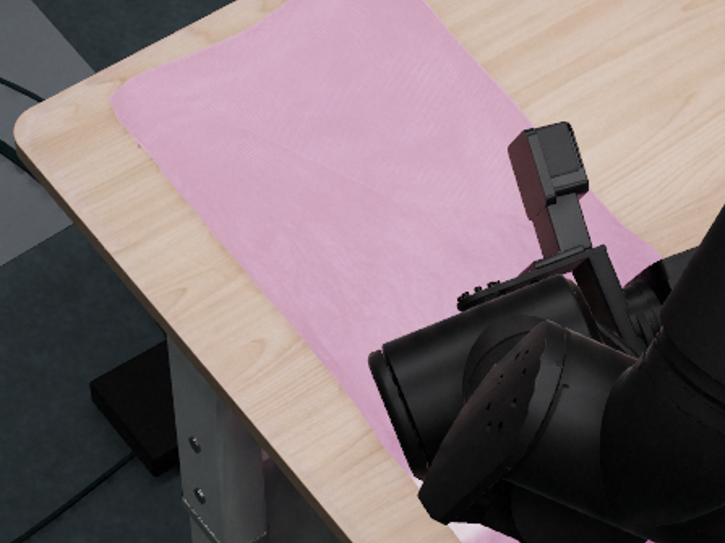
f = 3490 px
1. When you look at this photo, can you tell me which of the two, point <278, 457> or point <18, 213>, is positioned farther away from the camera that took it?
point <18, 213>
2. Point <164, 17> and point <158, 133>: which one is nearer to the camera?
point <158, 133>
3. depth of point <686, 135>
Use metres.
2.27 m
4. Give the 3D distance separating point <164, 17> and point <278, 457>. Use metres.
1.12 m
